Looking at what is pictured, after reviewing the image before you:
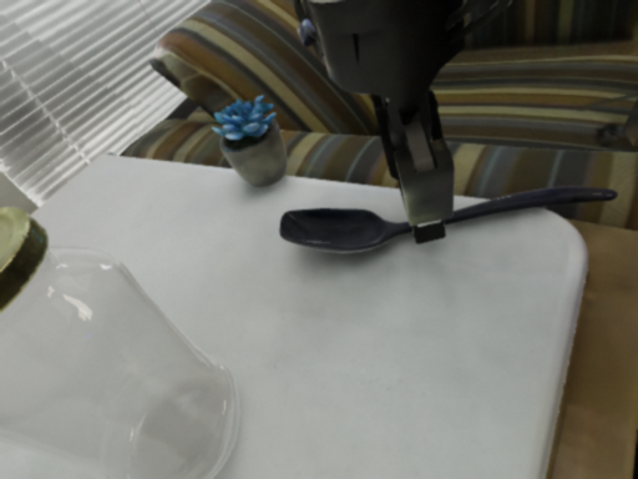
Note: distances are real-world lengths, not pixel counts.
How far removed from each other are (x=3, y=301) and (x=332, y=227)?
0.237 m

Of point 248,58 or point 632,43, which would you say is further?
point 632,43

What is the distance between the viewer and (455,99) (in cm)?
86.5

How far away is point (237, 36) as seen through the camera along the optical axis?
26.52 inches

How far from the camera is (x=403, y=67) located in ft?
0.669

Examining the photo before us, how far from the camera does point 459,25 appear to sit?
0.208 m

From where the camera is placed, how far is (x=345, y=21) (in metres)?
0.195

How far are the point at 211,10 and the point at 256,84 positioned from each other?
15.1 centimetres

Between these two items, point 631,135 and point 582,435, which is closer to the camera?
point 582,435

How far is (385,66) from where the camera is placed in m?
0.205

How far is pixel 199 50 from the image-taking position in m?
0.646

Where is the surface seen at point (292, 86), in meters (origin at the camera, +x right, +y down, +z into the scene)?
(-0.044, -0.251, 0.697)

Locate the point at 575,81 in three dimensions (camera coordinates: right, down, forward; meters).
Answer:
(0.482, -0.297, 0.798)

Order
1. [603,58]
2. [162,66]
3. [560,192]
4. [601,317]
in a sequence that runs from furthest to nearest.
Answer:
[603,58] → [162,66] → [560,192] → [601,317]

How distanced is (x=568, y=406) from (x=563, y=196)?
14.3 centimetres

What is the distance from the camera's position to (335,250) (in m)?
0.312

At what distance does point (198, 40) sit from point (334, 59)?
1.707ft
